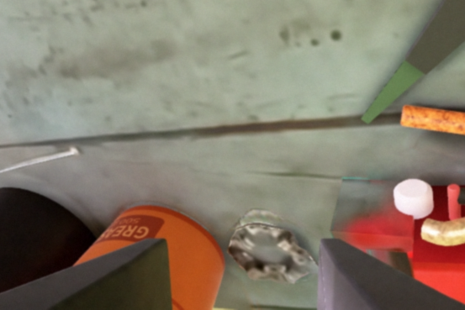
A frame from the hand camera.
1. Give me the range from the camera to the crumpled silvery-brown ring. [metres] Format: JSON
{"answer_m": 0.373}
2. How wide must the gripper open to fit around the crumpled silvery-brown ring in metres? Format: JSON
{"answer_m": 0.065}
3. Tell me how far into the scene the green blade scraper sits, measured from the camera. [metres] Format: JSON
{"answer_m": 0.238}
